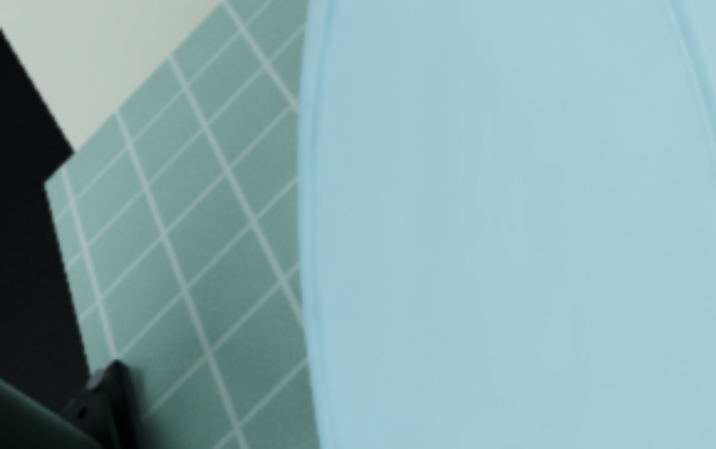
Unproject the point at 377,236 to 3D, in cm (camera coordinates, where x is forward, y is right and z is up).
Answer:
(21.5, 0.3, -0.2)

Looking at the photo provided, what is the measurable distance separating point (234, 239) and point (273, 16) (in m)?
0.14

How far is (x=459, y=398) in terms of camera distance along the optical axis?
18.9 centimetres

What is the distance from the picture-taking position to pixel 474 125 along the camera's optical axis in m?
0.18

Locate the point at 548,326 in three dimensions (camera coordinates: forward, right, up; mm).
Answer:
(161, 22, -12)

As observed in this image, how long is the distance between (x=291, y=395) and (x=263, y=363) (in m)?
0.03

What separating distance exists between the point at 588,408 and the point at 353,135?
81mm

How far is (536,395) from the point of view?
6.54 inches

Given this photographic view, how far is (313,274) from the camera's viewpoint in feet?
0.80

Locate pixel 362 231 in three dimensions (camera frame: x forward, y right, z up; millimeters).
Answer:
(221, 1, -1)

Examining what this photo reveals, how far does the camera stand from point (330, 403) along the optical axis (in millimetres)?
242

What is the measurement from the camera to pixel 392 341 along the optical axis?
212mm

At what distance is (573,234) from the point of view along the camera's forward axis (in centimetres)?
15.4

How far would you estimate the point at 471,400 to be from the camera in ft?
0.61

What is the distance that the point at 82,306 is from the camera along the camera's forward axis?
1.980ft
